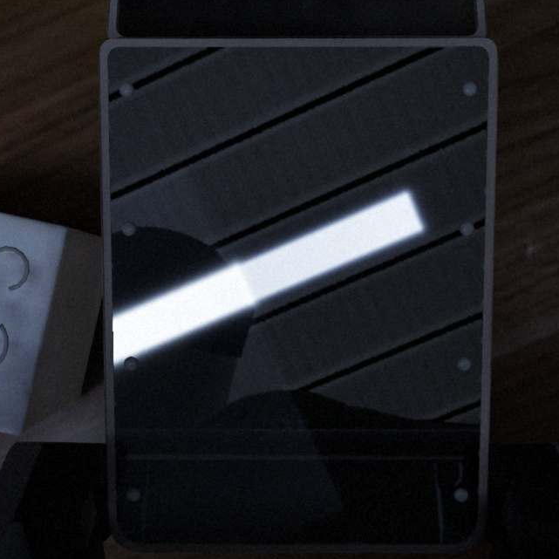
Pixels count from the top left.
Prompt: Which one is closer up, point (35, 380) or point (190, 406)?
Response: point (190, 406)

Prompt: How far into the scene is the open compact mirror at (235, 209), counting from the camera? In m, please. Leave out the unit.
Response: 0.107

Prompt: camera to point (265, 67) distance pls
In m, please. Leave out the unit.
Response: 0.105

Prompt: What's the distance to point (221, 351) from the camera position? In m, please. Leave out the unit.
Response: 0.109

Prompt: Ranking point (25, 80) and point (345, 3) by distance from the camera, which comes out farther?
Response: point (25, 80)

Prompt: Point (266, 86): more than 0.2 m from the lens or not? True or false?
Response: false

